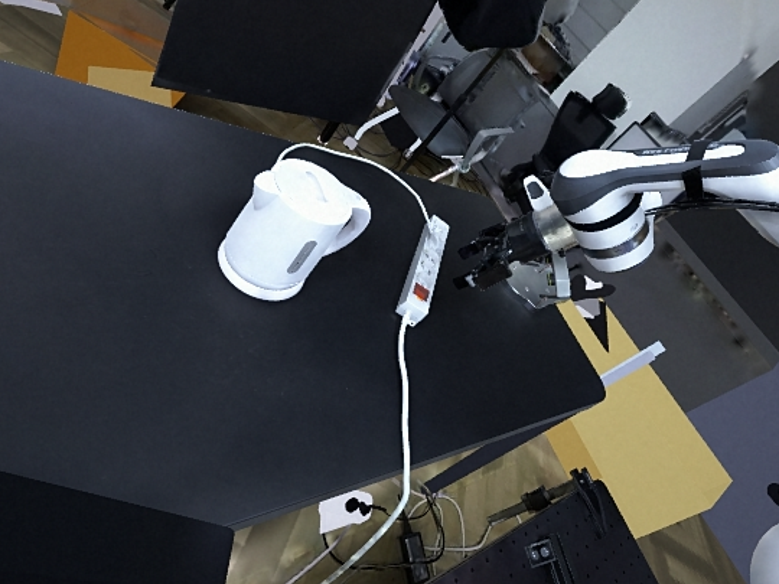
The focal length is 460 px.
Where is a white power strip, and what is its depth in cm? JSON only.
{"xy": [420, 271], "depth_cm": 91.2}
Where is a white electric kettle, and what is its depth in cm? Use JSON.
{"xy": [254, 247], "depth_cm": 62.8}
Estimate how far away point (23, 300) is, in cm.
49.2
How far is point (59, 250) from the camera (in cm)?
54.8
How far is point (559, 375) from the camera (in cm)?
106.4
